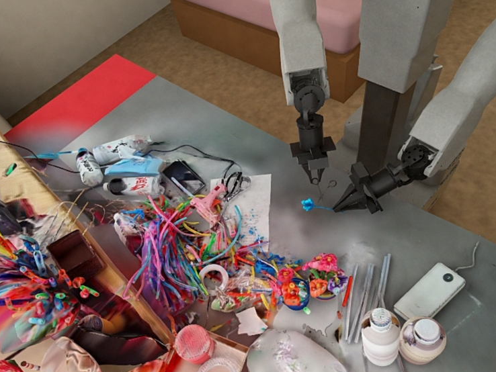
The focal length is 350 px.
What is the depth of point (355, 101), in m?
2.165
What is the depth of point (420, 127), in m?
0.788
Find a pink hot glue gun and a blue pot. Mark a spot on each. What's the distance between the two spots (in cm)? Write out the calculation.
Pink hot glue gun: pixel (208, 209), depth ~ 97.5 cm
Blue pot: pixel (291, 294), depth ~ 70.7 cm
Offset in the image plane ~ 27.3 cm
Depth offset = 97.5 - 70.7 = 26.8 cm
Straight-line distance = sqrt(offset in the image plane**2 + depth offset**2) = sqrt(27.3**2 + 26.8**2) = 38.3 cm
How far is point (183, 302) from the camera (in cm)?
83.8
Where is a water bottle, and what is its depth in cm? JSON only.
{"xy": [89, 165], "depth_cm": 111.6}
